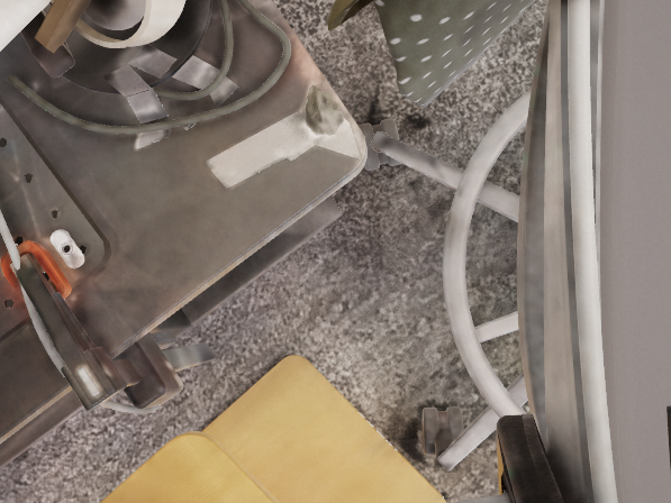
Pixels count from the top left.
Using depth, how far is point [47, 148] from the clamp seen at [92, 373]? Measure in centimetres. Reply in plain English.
The direct distance between point [47, 148] and the clamp seen at [92, 373] works out to 14 centimetres.
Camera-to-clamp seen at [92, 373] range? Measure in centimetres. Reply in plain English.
The distance between the lens and the clamp seen at [92, 373] is 51 centimetres.
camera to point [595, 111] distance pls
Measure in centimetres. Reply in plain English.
The camera is separated from point [595, 111] by 14 centimetres.
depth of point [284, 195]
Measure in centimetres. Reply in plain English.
The z-distance from the camera to point [284, 195] is 55 centimetres.
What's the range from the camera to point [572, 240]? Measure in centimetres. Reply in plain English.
The z-distance from the camera to point [572, 240] is 14 centimetres.
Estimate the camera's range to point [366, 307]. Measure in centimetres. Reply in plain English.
Looking through the camera, point [366, 307] is about 129 centimetres away.
